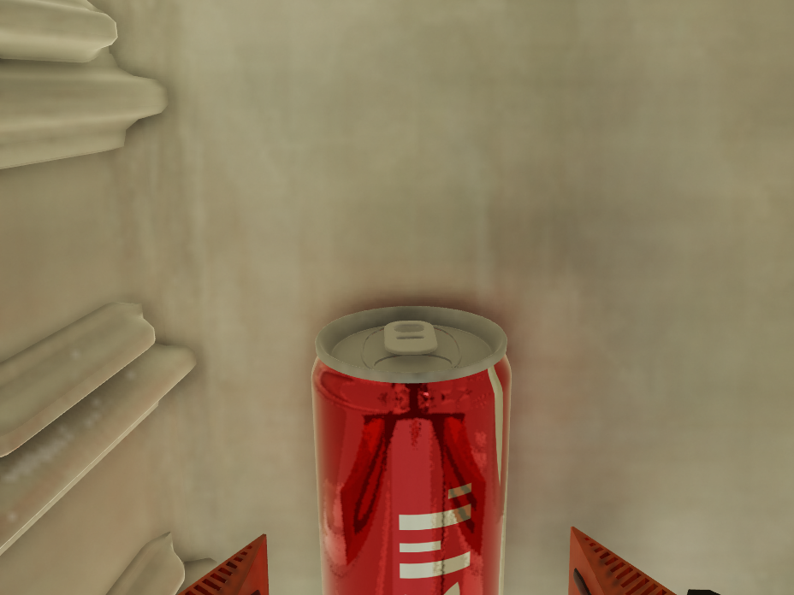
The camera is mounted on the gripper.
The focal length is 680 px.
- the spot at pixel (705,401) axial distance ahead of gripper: 3.9 cm
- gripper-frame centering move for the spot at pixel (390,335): Left 0.8 cm, up 6.4 cm
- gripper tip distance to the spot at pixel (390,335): 6.6 cm
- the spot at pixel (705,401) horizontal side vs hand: Right
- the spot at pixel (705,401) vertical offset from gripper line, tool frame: Up 3.5 cm
